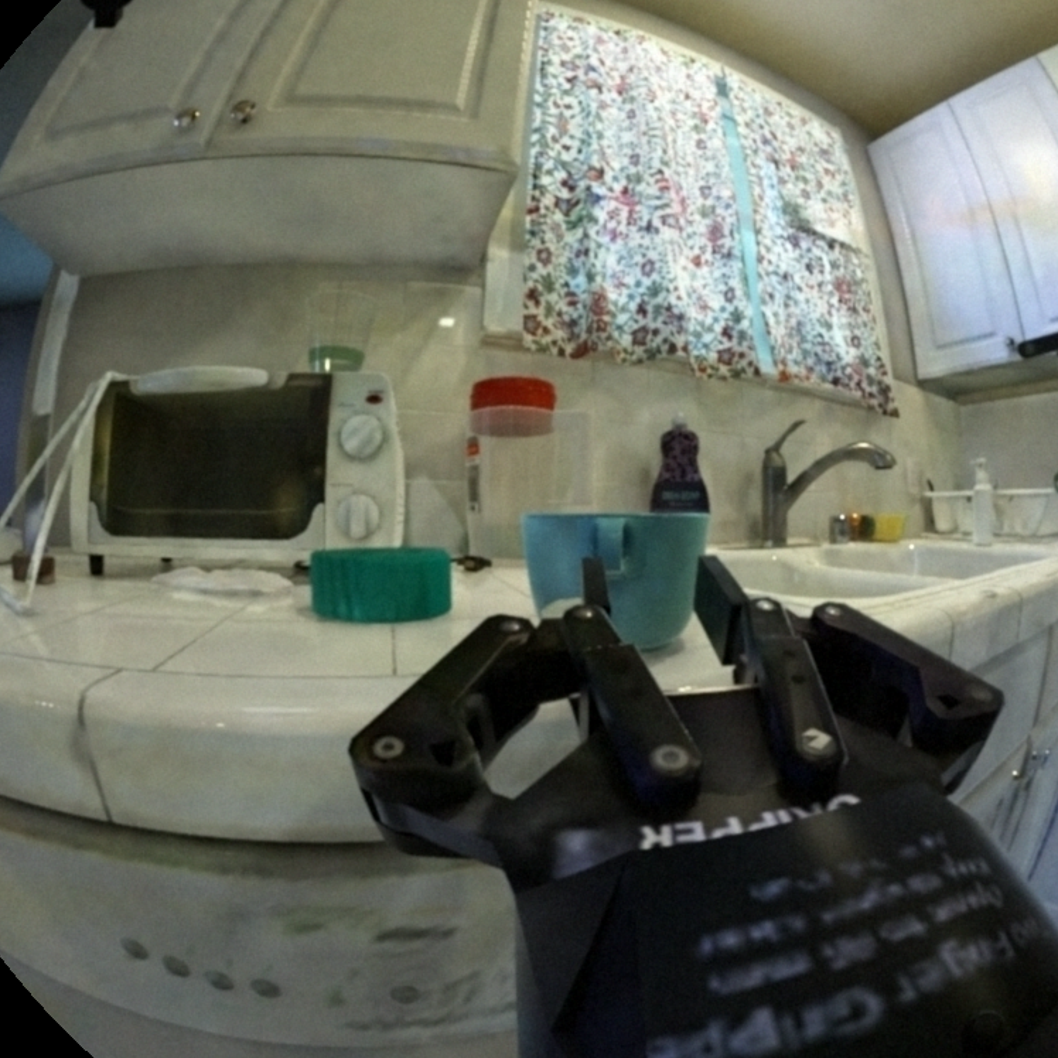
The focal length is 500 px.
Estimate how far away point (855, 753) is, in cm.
7.7
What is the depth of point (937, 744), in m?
0.078
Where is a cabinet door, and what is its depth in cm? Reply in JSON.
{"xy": [371, 51], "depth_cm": 40.9}
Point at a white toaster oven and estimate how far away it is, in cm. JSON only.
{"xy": [170, 446], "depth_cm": 37.4}
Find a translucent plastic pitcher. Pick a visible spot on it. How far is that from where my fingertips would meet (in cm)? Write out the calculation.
Where the fingertips would meet: pixel (650, 581), depth ~ 17.4 cm
Translucent plastic pitcher: pixel (501, 458), depth ~ 62.9 cm
Ahead = object depth - fingertip depth = 62.9 - 17.4 = 45.5 cm
Right of the fingertips ~ -12.5 cm
Down from the fingertips ~ -9.3 cm
Straight-line distance = sqrt(ahead**2 + right**2 + down**2) = sqrt(45.5**2 + (-12.5)**2 + (-9.3)**2) = 48.1 cm
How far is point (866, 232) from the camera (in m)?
1.172
